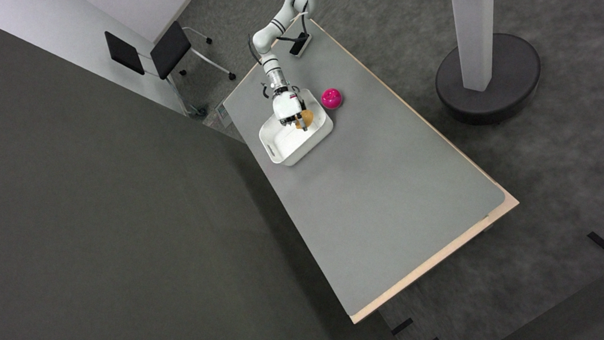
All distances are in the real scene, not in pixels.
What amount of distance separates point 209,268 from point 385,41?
6.091 ft

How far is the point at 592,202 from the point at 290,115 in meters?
1.382

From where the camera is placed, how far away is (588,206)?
1.290 metres

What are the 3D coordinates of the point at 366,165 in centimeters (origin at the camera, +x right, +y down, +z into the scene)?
(23.0, -1.6, 103.7)

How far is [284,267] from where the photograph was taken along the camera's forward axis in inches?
48.60

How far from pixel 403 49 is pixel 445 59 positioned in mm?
445

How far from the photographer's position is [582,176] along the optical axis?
132.4 cm

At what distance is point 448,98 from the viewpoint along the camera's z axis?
1.506 meters

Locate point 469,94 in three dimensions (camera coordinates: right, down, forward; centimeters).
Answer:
(83.2, -37.4, 145.8)

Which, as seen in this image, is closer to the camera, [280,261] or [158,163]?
[158,163]

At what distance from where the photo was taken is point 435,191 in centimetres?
89.9

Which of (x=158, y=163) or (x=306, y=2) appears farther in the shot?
(x=158, y=163)

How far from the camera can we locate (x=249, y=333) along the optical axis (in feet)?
2.757

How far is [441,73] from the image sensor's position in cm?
155.7

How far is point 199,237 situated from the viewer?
0.978m

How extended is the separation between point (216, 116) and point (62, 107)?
1896 mm

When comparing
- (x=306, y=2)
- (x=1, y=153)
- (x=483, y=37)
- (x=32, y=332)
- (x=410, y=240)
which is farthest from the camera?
(x=483, y=37)
